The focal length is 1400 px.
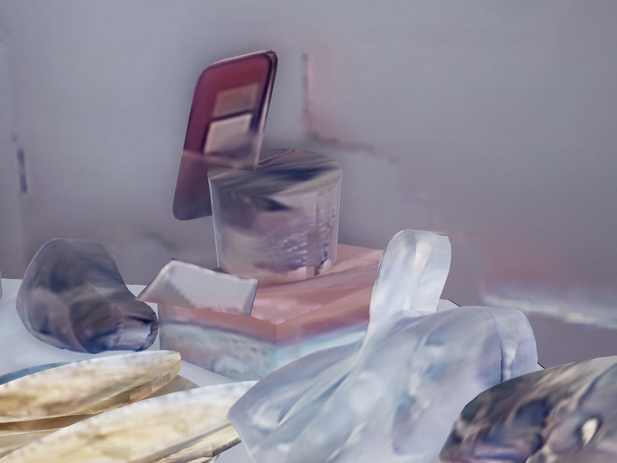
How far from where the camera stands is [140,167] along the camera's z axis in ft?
3.474

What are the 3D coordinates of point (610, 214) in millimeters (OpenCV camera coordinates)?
(222, -13, 1027)

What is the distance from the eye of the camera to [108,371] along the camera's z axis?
0.867 meters

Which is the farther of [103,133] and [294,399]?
[103,133]

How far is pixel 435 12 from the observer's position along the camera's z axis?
0.984m

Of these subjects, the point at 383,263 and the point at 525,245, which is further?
the point at 525,245

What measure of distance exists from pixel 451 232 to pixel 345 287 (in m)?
0.126

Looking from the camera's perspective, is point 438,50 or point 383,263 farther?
point 438,50

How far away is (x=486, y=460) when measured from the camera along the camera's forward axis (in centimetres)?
65.7

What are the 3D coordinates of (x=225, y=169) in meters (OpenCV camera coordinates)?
(-0.059, -0.044, 0.987)

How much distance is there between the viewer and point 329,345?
0.950m

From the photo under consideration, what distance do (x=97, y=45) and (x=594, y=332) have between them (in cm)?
43.1

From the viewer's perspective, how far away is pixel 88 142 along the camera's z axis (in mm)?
1056

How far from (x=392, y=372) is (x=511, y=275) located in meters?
0.328

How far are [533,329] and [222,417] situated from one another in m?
0.338

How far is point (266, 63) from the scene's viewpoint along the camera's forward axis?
0.973 metres

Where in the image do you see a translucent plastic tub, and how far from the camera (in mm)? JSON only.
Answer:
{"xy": [264, 234], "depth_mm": 953}

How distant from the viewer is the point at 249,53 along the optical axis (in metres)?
0.980
